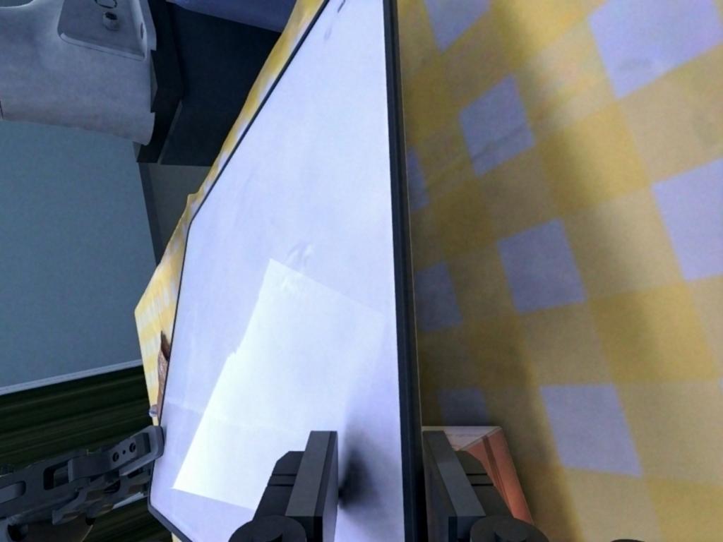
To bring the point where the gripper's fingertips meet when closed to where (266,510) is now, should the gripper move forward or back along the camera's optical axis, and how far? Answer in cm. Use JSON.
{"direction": "back", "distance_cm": 2.3}

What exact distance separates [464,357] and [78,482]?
274mm

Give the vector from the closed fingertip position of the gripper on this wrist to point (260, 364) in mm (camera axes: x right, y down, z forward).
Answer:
(-45, -13, 72)

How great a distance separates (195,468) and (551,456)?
0.176 m

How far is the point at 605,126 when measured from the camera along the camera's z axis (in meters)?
0.131

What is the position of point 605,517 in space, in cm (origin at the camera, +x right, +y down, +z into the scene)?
(8.1, 8.2, 14.3)

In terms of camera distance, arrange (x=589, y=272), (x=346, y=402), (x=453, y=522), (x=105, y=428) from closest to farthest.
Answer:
(x=453, y=522) < (x=346, y=402) < (x=589, y=272) < (x=105, y=428)

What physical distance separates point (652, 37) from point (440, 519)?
0.135 meters

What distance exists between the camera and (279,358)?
0.162 meters

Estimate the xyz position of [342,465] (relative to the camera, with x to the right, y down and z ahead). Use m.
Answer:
(-0.005, 0.051, 0.114)

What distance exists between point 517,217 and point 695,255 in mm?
55

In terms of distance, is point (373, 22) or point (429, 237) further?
point (429, 237)

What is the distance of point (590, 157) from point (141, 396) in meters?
1.788

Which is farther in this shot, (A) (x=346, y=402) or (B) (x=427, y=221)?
(B) (x=427, y=221)

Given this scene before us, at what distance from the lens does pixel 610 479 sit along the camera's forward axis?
0.461 ft

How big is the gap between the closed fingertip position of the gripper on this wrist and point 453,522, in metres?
0.034

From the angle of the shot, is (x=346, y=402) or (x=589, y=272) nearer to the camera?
(x=346, y=402)

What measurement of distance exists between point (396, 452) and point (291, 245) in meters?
0.097

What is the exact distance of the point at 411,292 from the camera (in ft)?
0.342

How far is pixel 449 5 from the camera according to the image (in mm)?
172

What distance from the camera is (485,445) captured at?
162mm

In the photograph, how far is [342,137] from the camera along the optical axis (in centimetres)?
14.8

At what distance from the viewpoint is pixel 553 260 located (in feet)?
0.487

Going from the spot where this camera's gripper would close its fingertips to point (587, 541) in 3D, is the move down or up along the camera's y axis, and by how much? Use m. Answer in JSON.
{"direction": "down", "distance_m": 0.043}

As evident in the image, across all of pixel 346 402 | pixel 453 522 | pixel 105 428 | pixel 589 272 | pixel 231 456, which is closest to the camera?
pixel 453 522

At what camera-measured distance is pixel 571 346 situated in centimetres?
14.6

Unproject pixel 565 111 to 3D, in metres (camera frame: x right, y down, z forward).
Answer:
(0.066, -0.052, 0.140)
